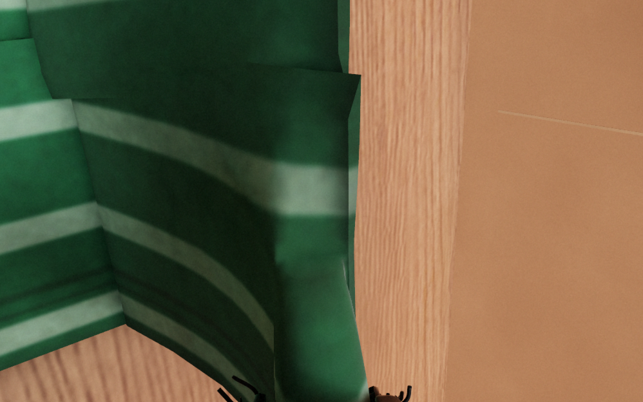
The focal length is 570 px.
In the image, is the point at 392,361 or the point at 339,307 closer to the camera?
the point at 339,307

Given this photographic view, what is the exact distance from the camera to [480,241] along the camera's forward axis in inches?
13.11

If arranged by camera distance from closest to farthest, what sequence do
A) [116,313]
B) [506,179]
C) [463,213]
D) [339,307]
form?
[339,307] → [116,313] → [506,179] → [463,213]

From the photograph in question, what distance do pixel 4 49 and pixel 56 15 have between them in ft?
0.045

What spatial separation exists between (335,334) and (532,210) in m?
0.255

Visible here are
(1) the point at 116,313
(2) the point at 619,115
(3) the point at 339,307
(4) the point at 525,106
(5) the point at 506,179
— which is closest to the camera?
(3) the point at 339,307

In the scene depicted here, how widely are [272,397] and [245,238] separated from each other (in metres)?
0.032

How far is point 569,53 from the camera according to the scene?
26.5cm

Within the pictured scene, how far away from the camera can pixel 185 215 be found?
4.61 inches

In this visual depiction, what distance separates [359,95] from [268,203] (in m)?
0.021

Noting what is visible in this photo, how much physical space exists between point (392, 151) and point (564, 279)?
0.123m

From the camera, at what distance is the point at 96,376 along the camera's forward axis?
0.587ft

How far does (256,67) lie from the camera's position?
0.092m

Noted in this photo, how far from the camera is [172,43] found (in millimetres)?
104

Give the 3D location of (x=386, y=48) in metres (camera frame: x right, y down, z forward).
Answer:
(0.029, -0.066, 0.248)

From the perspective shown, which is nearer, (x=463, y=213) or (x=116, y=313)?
(x=116, y=313)

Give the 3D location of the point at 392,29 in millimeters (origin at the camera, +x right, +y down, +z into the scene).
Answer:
(31, -74, 247)

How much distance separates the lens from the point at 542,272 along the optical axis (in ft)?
1.022

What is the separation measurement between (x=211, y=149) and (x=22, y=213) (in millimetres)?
60

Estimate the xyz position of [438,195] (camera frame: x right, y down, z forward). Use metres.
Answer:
(0.065, -0.003, 0.315)

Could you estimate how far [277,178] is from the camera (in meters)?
0.087

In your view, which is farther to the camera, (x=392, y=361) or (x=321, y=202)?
(x=392, y=361)

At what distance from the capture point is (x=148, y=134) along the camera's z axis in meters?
0.116
